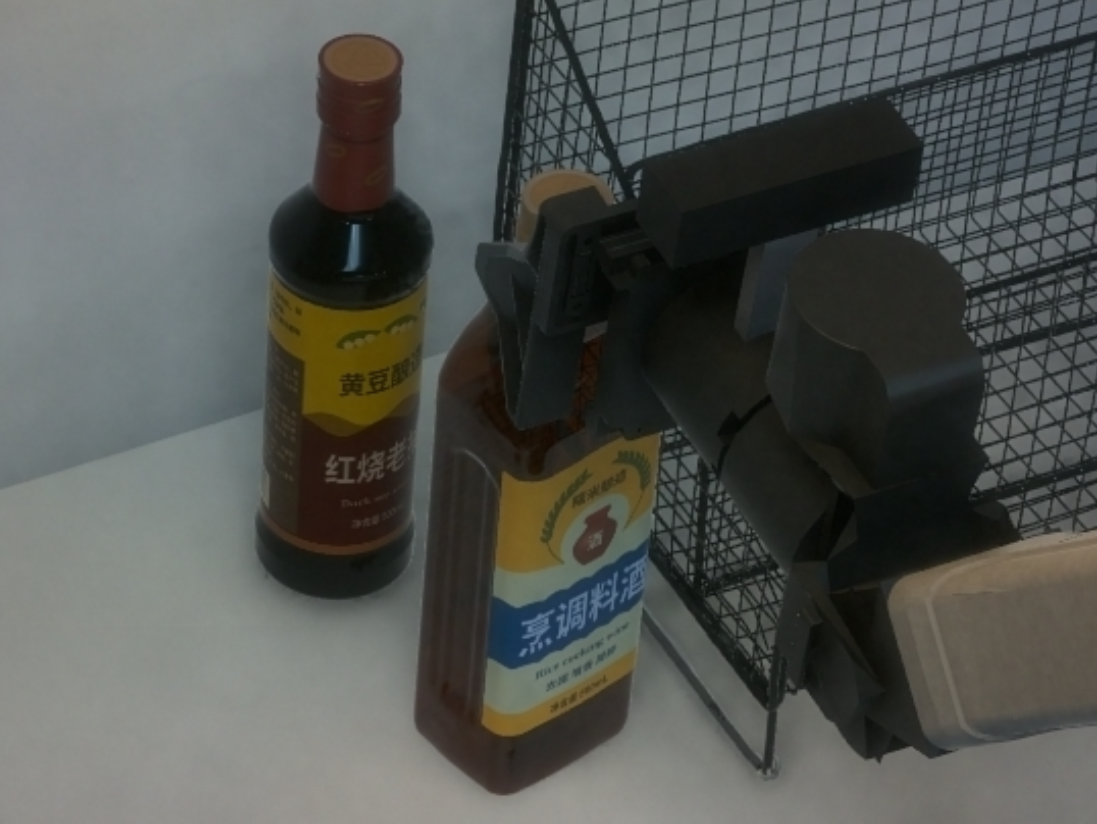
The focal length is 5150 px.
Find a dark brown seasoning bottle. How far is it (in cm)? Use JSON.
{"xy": [331, 272], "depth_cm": 191.7}
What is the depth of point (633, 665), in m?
1.951
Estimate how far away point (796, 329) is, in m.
1.614
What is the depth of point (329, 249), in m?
1.917
